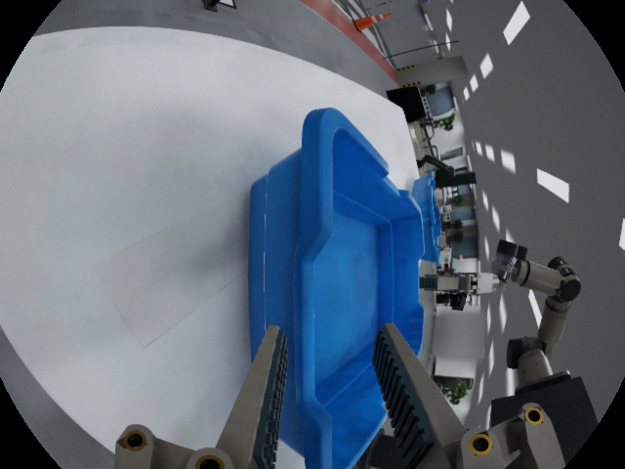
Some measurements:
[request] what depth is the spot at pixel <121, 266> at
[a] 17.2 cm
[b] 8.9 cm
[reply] b
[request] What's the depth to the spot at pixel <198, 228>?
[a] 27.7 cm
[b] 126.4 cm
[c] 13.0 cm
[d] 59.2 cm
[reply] c
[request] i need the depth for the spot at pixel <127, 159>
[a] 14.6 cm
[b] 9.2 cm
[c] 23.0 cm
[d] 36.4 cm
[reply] b
